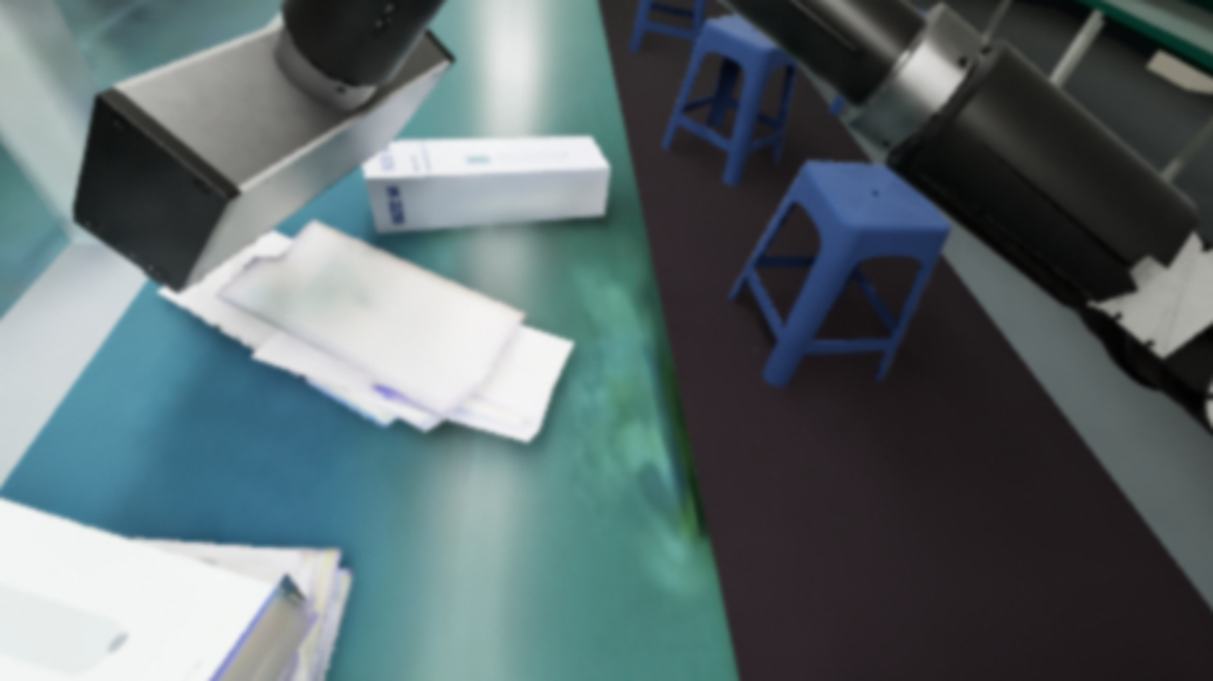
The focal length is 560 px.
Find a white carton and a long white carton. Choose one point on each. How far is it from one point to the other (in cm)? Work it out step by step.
White carton: pixel (158, 635), depth ≈ 17.1 cm
Long white carton: pixel (491, 176), depth ≈ 41.2 cm
Gap across the image ≈ 21.8 cm
Depth gap = 41.2 − 17.1 = 24.1 cm
Straight-line distance = √(gap across the image² + depth gap²) = √(21.8² + 24.1²) = 32.5 cm
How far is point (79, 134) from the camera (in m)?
0.309
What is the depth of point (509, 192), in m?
0.426
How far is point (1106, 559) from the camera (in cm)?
123.5
